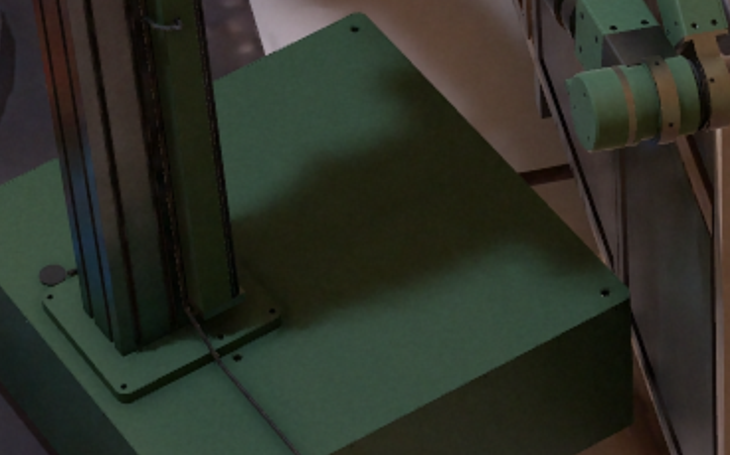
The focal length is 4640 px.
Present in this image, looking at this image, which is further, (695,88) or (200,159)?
(200,159)

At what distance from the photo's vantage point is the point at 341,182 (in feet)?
15.60

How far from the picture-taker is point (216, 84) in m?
4.87

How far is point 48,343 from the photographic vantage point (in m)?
4.63

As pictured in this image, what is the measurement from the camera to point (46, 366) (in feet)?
15.32

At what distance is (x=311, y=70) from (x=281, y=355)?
403mm

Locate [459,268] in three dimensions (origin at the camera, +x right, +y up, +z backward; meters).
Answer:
(0.095, -0.041, -4.661)

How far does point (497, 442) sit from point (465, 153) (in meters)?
0.32

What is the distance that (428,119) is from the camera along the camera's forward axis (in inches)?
189.36

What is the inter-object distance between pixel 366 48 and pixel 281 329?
40.5 cm

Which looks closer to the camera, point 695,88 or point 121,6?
point 695,88

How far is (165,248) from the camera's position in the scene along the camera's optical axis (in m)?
4.53

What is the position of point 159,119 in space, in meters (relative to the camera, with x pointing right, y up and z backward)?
(-0.194, 0.102, -4.386)

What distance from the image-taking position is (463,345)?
15.053ft

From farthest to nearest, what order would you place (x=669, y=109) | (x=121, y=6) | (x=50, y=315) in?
1. (x=50, y=315)
2. (x=121, y=6)
3. (x=669, y=109)

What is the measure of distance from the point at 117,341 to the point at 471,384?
13.86 inches

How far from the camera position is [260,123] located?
4.82 metres
